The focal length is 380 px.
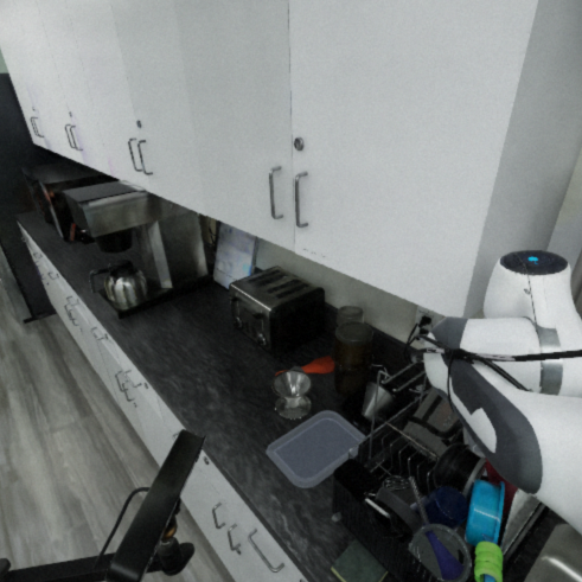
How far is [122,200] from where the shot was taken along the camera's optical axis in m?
1.389

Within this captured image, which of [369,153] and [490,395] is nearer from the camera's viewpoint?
[490,395]

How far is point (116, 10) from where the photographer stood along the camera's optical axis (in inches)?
44.55

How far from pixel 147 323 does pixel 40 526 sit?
1087mm

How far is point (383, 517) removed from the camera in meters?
0.683

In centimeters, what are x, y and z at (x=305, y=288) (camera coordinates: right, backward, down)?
(4.6, -128.8, -0.4)

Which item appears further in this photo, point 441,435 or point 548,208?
point 441,435

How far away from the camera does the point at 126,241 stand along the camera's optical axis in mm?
1478

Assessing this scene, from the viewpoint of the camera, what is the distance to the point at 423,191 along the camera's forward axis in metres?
0.581

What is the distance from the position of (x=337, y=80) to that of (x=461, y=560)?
2.557 ft

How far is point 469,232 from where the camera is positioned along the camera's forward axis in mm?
546

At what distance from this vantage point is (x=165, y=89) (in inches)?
42.20

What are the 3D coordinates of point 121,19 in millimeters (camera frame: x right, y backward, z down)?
(-482, -1129, -765)

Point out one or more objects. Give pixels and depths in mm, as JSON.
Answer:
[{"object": "toaster", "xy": [276, 319], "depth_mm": 1185}, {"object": "brown canister", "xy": [347, 345], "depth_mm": 1000}]

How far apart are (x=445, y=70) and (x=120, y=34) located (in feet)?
3.512

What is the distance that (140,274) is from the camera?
158.1 centimetres

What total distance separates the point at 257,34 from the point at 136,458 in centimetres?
195.7

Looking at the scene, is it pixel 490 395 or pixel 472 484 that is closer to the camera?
pixel 490 395
